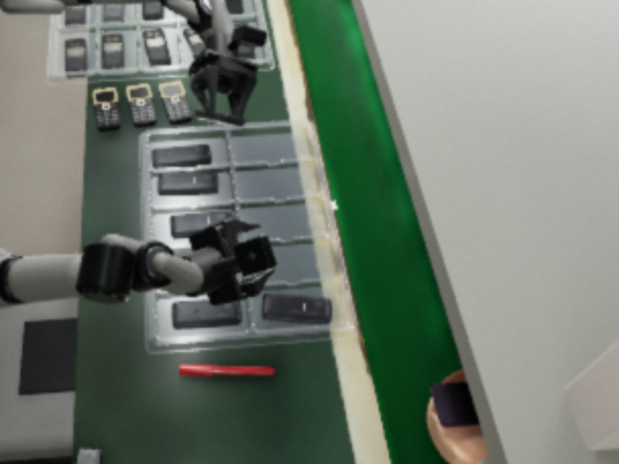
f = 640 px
Is the black phone located at [178, 188] less than 200 cm from the camera? Answer: yep
What is the distance between the camera and the clear plastic tray located at [275, 180]? Answer: ~118.2 cm
Distance from the clear plastic tray located at [275, 180] to the black phone located at [178, 188]? Answer: ~17.8 cm
In the actual world, point [275, 33] is how far from point [306, 312]? Answer: ~70.1 cm
